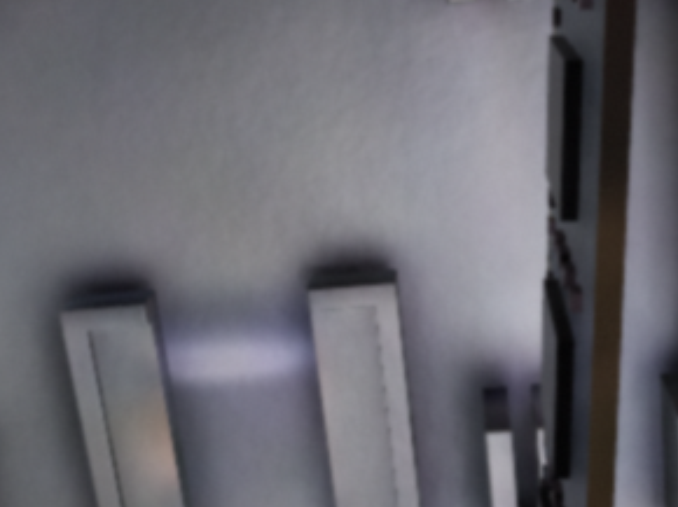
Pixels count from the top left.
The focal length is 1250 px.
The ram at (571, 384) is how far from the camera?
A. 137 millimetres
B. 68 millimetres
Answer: B. 68 millimetres
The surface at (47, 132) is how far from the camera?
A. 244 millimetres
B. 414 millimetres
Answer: A. 244 millimetres
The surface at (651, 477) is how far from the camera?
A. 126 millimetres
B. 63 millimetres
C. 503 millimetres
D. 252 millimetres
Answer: D. 252 millimetres
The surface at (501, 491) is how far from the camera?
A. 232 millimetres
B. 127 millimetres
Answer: A. 232 millimetres
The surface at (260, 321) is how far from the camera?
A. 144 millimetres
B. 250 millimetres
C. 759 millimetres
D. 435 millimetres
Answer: B. 250 millimetres
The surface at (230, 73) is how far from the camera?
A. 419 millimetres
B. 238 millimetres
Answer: B. 238 millimetres
